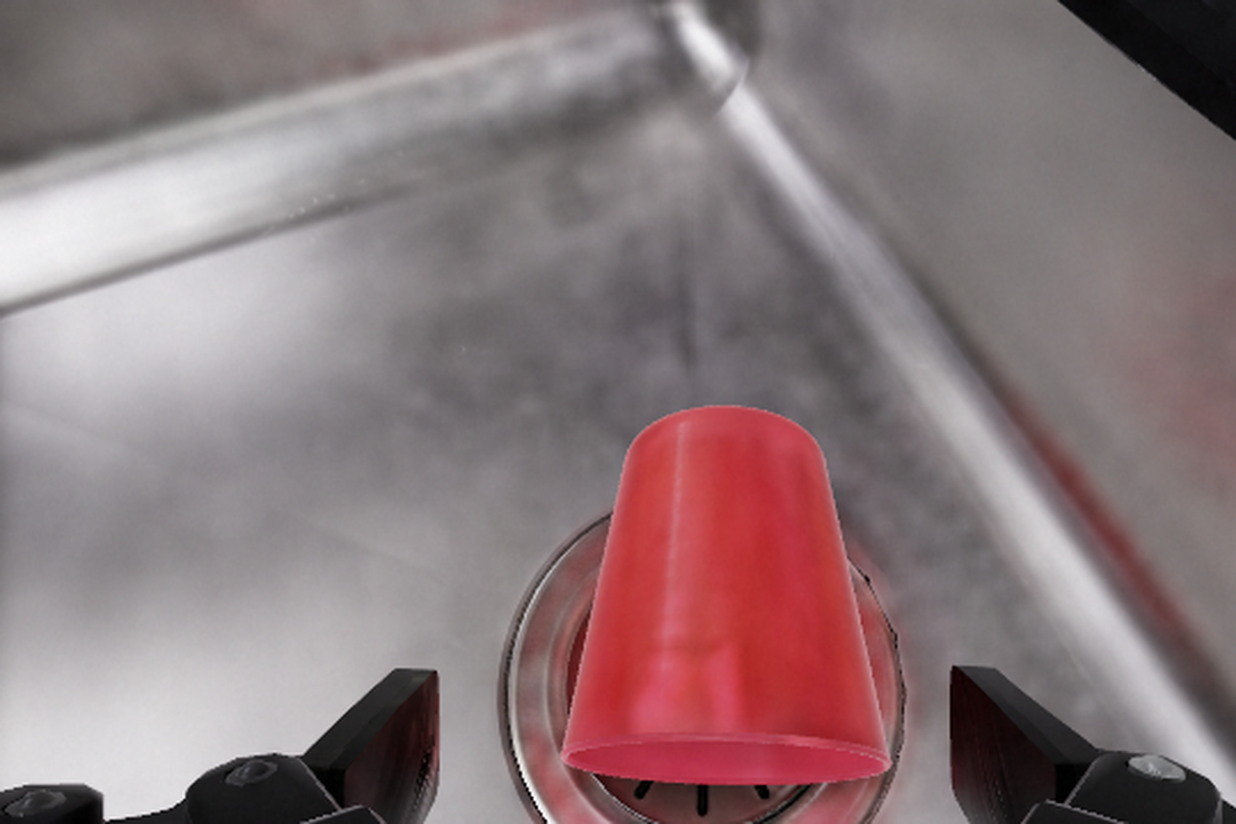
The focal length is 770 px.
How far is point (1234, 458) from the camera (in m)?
0.175
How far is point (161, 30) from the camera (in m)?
0.271
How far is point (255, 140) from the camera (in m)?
0.307
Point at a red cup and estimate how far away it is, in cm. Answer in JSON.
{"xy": [754, 616], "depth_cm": 16.5}
